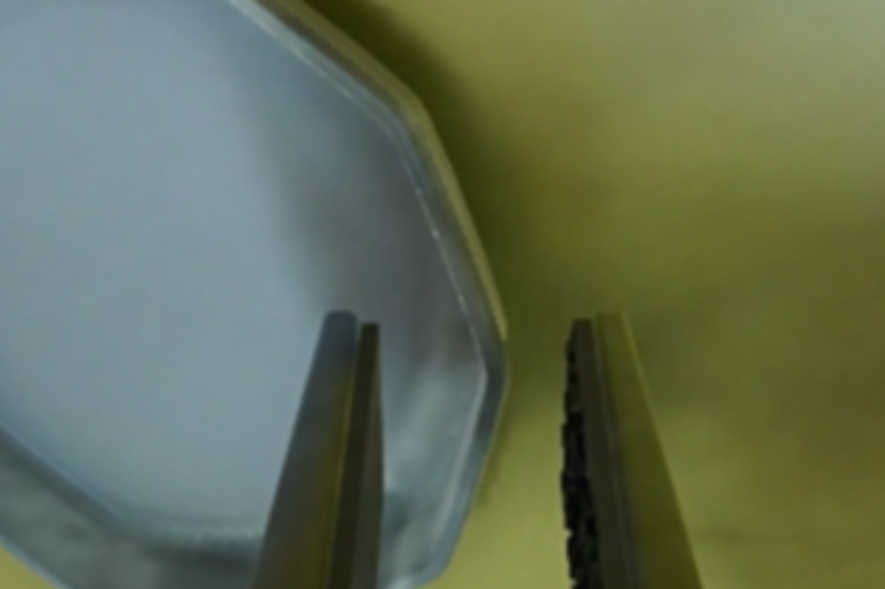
To be level with point x=170, y=443, the gripper must still advance 1.4 inches.
Point x=46, y=212 sits 2.9 inches from the gripper's fingertips.
To reach point x=170, y=443, the hand has to go left.
